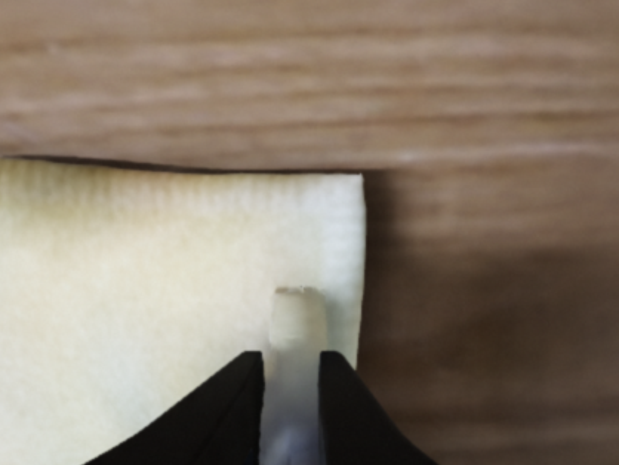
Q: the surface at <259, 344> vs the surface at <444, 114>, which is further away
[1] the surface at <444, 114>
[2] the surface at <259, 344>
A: 1
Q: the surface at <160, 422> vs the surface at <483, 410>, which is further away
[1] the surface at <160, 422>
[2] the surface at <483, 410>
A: 2
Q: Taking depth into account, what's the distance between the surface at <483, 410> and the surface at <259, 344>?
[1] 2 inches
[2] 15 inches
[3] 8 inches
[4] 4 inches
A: 1
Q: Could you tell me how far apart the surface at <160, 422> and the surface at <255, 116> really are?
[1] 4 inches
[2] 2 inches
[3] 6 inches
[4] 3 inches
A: 4
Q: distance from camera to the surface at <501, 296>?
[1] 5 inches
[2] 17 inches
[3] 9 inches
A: 1
